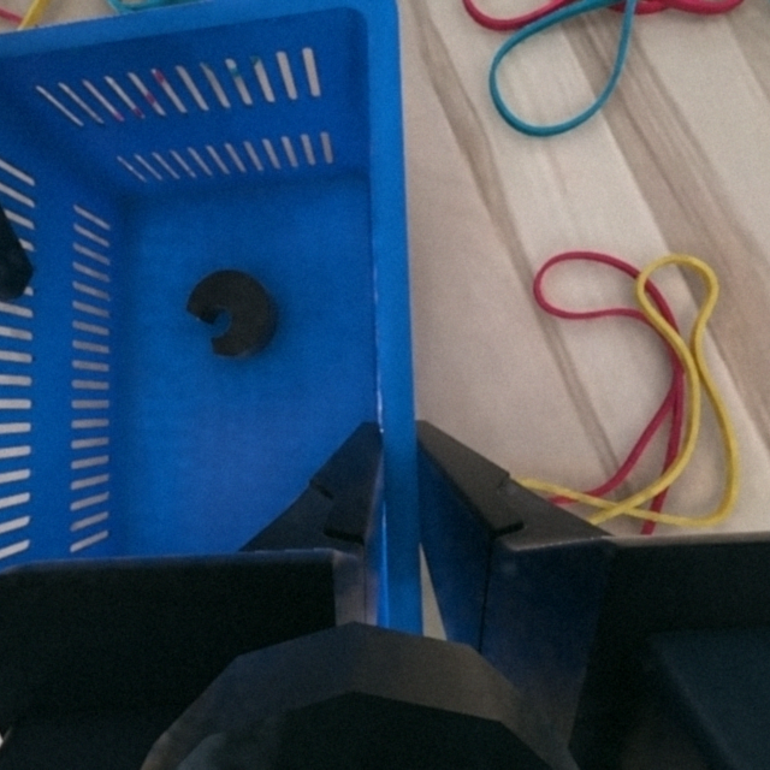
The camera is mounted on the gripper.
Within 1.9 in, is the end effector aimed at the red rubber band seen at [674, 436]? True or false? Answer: False
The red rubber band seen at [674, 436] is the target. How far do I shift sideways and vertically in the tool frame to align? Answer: Move the gripper 9.1 cm to the right and 1.6 cm down.
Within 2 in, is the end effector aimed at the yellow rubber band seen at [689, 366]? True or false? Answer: False
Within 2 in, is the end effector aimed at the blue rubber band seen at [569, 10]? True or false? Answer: False
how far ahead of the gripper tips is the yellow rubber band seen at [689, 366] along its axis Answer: 3.4 cm or so.
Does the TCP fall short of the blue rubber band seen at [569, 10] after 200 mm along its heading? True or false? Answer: False
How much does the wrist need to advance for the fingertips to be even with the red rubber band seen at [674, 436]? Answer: Something like 2.9 cm.
